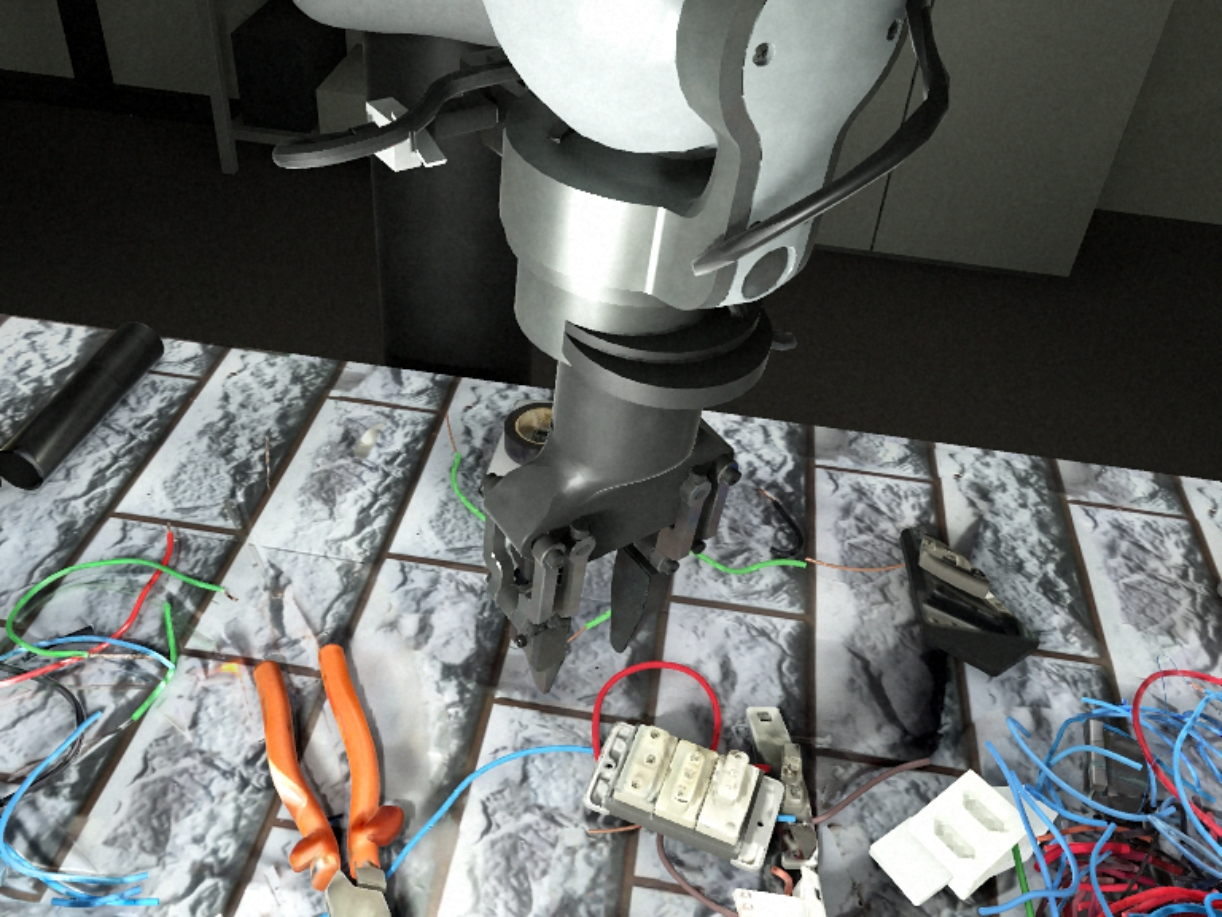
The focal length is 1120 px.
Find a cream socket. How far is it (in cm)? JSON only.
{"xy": [662, 798], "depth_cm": 56.1}
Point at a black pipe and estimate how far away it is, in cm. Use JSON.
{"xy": [121, 368], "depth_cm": 80.3}
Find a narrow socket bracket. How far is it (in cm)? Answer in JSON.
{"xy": [770, 753], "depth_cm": 61.5}
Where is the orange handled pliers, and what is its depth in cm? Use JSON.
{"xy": [369, 820], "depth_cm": 55.3}
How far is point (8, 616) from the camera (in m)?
0.647
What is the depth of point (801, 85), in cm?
24.2
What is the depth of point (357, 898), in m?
0.525
